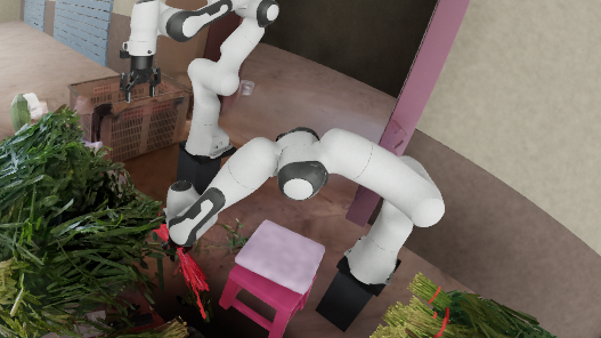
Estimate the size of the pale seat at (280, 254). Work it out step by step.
Physical size ≈ 24.3 cm
Edges: (248, 239), (315, 271)
Apparent size = √((315 - 248)² + (271 - 239)²) = 74 px
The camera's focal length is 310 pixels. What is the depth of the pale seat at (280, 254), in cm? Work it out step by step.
Depth = focal length · physical size / apparent size = 310 · 24.3 / 74 = 101.8 cm
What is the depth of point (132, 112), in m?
1.360
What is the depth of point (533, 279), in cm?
125.2
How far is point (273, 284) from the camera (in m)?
0.938
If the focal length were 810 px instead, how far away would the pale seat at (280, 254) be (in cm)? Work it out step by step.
Depth = focal length · physical size / apparent size = 810 · 24.3 / 74 = 266.0 cm
